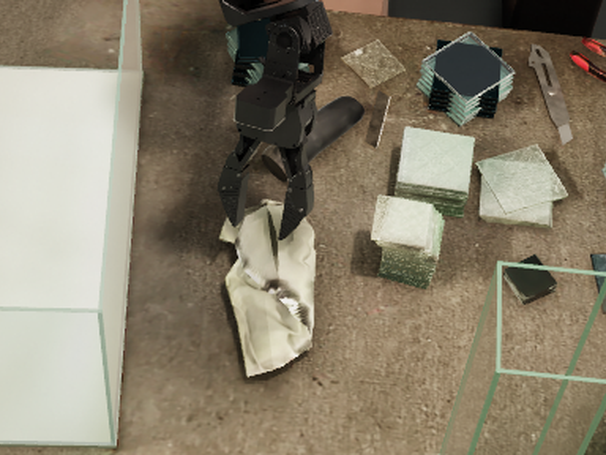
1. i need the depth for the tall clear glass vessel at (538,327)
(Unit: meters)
Roughly 1.50 m.
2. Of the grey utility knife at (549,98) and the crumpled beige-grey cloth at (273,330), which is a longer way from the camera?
The grey utility knife.
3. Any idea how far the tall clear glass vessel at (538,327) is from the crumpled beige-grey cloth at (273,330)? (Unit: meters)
Roughly 0.41 m.
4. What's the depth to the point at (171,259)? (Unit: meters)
Roughly 1.89 m.
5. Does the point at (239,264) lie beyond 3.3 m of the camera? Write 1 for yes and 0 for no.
0
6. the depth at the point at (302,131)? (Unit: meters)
Roughly 1.71 m.
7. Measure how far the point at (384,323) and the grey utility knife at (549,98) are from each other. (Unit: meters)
Roughly 0.44 m.
